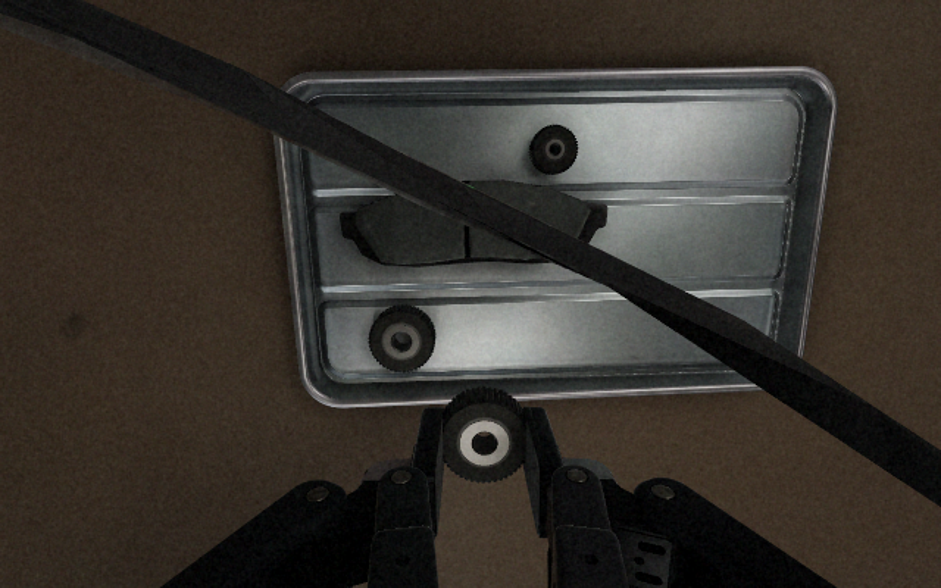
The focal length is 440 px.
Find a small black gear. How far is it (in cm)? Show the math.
Pixel: (546, 156)
Edge pixels: (553, 125), (553, 174)
Span in the image = 174 - 125 = 49 px
True span ≈ 2.0 cm
Distance = focal length * true span / span in the image = 440 * 2.0 / 49 = 18.0 cm
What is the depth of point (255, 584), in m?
0.08
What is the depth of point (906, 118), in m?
0.20
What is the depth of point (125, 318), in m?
0.21
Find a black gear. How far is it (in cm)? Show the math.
Pixel: (494, 407)
Edge pixels: (484, 386), (484, 483)
Span in the image = 483 - 386 = 97 px
True span ≈ 3.2 cm
Distance = focal length * true span / span in the image = 440 * 3.2 / 97 = 14.5 cm
